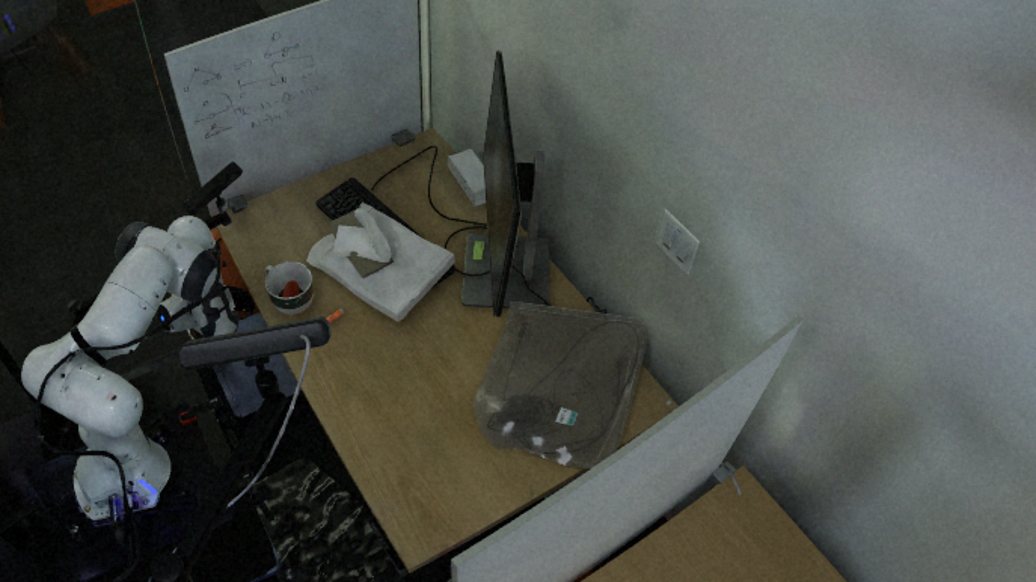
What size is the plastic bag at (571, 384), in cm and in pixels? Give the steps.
Real size ~ 35.2 cm
Opposite edges: (488, 364), (633, 399)
Size in pixels = sqrt((633 - 488)**2 + (399 - 364)**2) = 149 px
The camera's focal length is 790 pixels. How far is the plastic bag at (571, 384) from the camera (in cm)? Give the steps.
Distance = focal length * real size / size in pixels = 790 * 35.2 / 149 = 186.6 cm
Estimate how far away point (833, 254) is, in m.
1.254
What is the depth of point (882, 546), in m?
1.352
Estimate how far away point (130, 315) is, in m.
1.286
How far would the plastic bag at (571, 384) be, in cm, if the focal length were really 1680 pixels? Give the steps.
Distance = focal length * real size / size in pixels = 1680 * 35.2 / 149 = 396.9 cm
